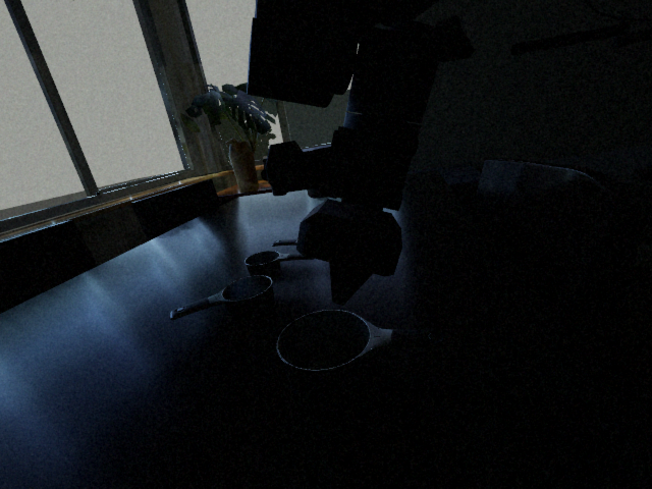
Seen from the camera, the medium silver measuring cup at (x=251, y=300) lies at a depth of three hundred ninety-nine millimetres.
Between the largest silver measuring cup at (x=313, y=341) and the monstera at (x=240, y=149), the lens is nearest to the largest silver measuring cup.
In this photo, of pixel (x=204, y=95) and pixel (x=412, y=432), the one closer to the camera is pixel (x=412, y=432).
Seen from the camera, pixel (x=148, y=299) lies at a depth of five hundred twenty-eight millimetres.
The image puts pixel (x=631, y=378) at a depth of one thousand one hundred thirty-three millimetres.
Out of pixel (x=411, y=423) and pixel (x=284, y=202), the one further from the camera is pixel (x=284, y=202).
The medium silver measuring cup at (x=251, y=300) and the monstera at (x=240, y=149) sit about one thousand two hundred eighty-four millimetres from each other.
